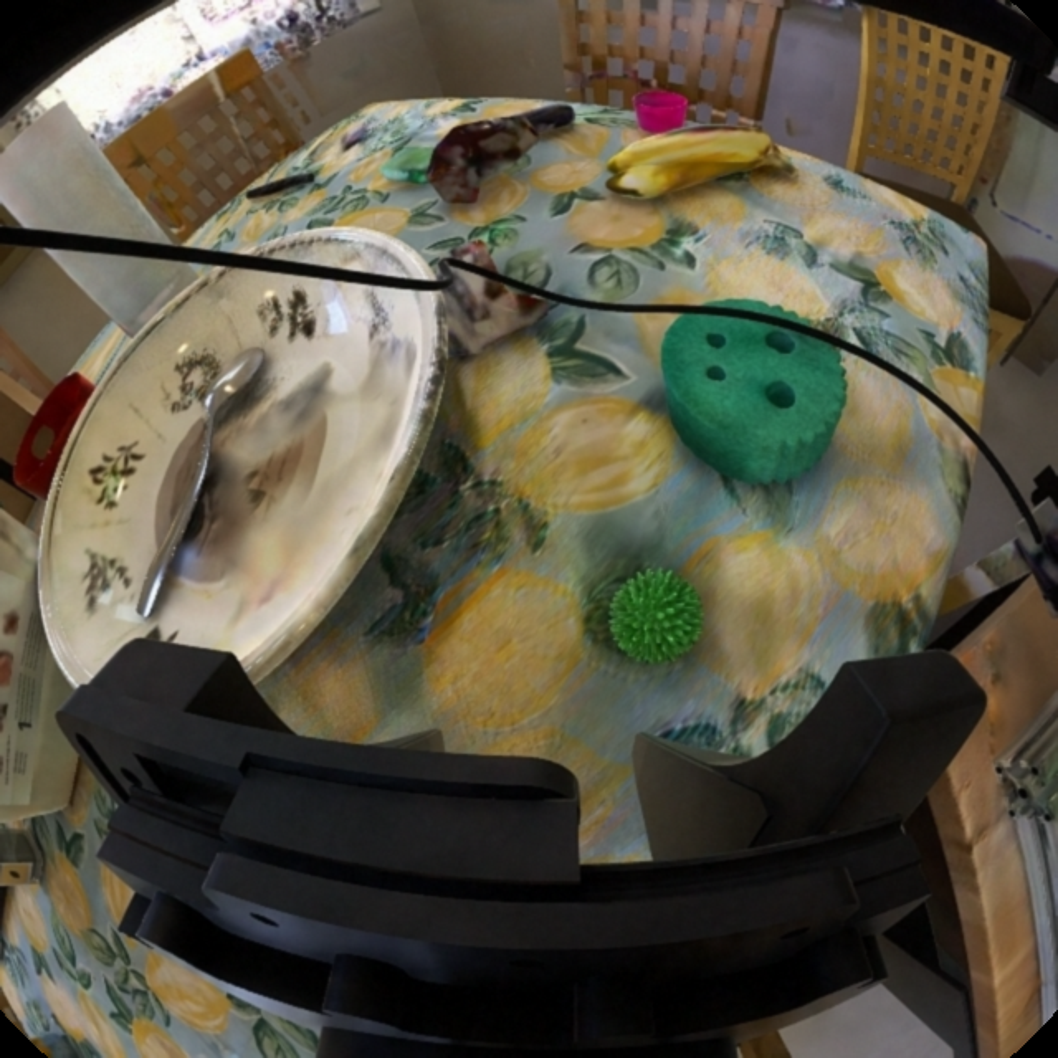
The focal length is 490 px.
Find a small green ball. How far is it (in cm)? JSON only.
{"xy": [638, 607], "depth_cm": 18.5}
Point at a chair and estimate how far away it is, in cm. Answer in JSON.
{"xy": [124, 151], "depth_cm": 48.1}
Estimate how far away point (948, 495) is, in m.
0.201
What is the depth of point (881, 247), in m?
0.277
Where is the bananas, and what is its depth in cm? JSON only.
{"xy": [695, 156], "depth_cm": 29.5}
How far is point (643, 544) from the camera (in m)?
0.226
